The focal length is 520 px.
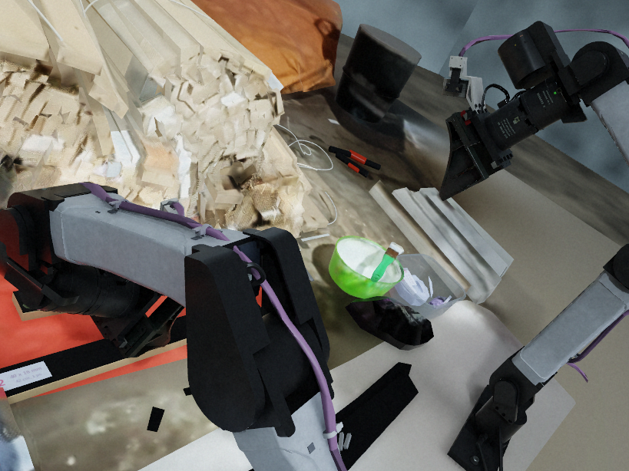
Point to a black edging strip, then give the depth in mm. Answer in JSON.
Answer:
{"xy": [358, 420], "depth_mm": 731}

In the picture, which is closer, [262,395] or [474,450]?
[262,395]

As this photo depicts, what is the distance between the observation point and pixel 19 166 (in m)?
0.725

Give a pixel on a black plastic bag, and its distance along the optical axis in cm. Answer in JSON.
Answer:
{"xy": [371, 314], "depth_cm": 89.5}

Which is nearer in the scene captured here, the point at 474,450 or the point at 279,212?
the point at 474,450

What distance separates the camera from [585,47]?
2.095ft

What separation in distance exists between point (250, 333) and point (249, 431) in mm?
77

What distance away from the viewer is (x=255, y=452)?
367 millimetres

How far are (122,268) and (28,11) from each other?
1.273 feet

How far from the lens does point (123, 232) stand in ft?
1.347

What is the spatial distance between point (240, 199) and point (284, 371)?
1.894 feet

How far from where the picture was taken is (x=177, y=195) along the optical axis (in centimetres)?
82.2

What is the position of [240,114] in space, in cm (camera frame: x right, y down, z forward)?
(-11.9, -19.3, 85.1)

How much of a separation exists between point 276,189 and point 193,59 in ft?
0.971

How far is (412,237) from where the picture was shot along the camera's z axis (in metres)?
1.276

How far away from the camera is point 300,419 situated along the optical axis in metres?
0.364

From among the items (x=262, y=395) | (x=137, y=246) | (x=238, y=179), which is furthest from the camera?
(x=238, y=179)

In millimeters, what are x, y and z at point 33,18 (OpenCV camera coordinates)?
(-317, -244, 615)

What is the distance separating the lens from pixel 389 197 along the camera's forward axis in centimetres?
137.3
